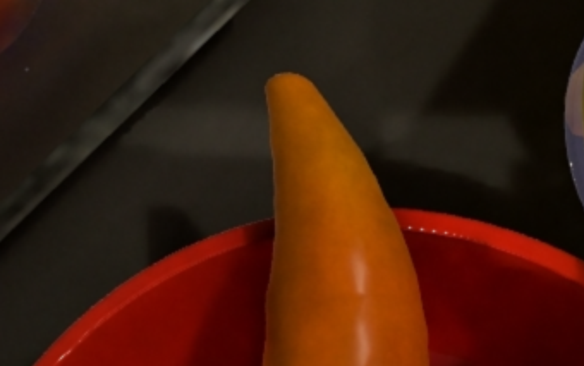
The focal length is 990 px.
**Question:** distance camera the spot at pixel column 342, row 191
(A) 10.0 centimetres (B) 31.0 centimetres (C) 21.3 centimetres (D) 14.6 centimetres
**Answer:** (D) 14.6 centimetres

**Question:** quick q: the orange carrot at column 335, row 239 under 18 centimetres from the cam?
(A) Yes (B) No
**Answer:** (A) Yes

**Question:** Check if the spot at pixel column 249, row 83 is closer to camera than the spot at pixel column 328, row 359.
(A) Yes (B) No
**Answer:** (B) No

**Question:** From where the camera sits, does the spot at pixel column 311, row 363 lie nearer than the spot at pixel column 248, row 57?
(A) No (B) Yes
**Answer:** (B) Yes

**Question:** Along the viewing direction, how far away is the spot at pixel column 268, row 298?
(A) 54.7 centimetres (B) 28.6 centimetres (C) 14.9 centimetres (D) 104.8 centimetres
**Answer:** (C) 14.9 centimetres

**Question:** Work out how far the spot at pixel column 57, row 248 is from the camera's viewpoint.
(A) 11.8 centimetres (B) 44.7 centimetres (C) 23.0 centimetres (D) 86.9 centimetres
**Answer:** (C) 23.0 centimetres

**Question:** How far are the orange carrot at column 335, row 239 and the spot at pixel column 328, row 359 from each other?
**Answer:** 1.7 centimetres

